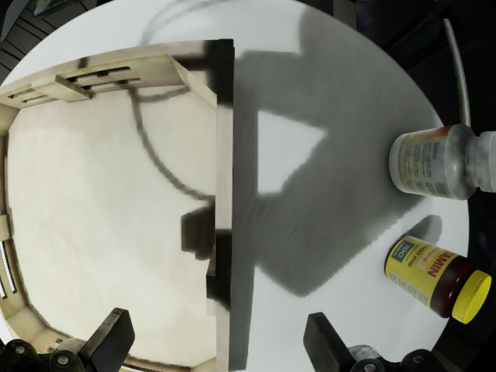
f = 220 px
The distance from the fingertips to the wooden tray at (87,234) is 142 mm.
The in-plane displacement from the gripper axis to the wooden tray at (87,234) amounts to 123 mm to the left and 17 mm up.
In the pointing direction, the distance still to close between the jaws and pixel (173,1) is 71 mm.
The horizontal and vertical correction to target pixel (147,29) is 70 mm to the left and 209 mm up.
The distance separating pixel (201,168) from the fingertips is 104 mm.
